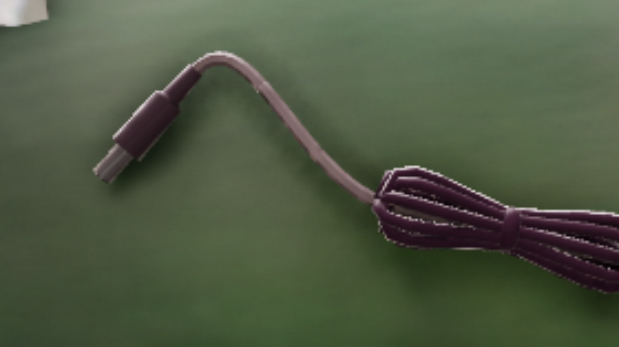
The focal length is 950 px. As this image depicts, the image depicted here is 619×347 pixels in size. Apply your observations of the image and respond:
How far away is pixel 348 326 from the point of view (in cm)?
24.6

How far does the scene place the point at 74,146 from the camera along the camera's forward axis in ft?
0.88

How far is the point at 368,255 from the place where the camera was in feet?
0.82

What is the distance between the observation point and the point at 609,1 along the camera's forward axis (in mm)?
265

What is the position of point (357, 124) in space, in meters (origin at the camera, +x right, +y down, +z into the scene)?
(0.013, -0.013, 0.261)

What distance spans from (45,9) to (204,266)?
0.09m

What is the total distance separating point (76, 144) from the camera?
0.876 ft

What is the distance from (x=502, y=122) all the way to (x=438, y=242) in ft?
0.15

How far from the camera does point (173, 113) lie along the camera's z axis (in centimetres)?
25.8

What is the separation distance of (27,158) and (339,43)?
9.0cm

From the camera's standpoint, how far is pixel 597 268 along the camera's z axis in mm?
227

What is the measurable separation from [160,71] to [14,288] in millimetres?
70

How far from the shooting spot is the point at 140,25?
27.5 cm

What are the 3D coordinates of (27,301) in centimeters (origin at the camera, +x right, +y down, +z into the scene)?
(-7.3, 3.4, 25.6)

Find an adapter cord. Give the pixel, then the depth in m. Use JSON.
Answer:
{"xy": [553, 250], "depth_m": 0.230}

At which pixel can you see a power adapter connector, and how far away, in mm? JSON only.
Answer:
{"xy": [113, 164], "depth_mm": 258}
